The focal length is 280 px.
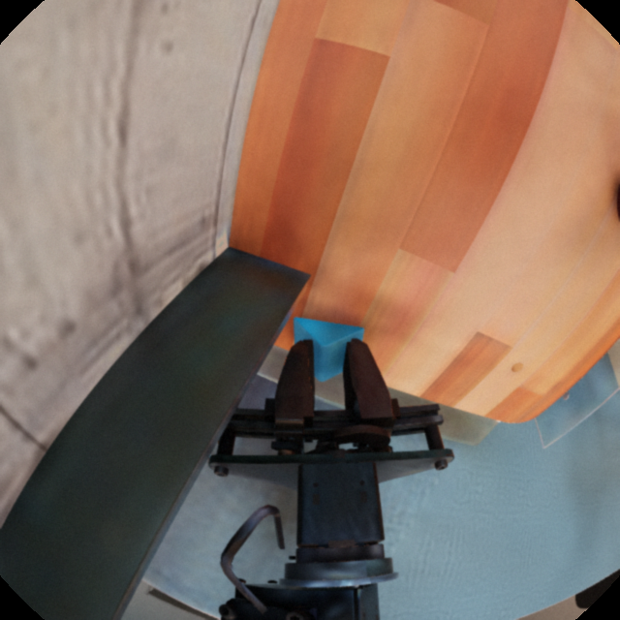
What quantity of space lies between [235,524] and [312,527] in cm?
12.6

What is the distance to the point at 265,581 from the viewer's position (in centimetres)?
12.9

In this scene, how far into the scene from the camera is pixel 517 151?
77 millimetres

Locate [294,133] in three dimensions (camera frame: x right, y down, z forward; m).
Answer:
(-0.006, -0.071, 0.097)

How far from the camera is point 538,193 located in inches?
3.27

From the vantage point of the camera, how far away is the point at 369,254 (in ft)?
0.401

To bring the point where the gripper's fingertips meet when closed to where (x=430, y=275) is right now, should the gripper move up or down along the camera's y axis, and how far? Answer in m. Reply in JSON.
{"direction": "up", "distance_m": 0.040}

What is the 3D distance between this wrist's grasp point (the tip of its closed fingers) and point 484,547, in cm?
25.4

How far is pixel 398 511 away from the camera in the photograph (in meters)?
0.180

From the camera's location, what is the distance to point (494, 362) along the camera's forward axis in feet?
0.458

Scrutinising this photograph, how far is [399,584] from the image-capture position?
5.43 inches

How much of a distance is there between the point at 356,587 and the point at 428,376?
128mm

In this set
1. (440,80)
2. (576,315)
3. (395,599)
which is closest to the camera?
(440,80)

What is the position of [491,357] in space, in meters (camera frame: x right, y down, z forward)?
(0.105, 0.028, 0.138)

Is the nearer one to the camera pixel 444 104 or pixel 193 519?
pixel 444 104

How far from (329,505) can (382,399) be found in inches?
1.88

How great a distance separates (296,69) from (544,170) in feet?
0.352

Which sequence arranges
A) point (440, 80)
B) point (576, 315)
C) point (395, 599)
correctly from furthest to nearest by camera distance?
point (395, 599) → point (576, 315) → point (440, 80)

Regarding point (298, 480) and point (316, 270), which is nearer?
point (298, 480)

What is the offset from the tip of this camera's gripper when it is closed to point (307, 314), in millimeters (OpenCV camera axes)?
(-11, -22, 2)

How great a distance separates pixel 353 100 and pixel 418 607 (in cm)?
33.2

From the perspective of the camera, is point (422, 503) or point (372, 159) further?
point (422, 503)

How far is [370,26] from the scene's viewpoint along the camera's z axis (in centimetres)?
6.4

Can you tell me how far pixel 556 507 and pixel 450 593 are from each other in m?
0.192

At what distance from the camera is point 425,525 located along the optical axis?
174mm

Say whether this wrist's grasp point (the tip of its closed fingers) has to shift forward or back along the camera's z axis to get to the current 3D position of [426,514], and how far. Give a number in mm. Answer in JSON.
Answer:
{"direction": "forward", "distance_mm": 31}

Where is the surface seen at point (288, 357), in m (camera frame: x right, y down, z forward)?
(-0.010, 0.022, 0.128)
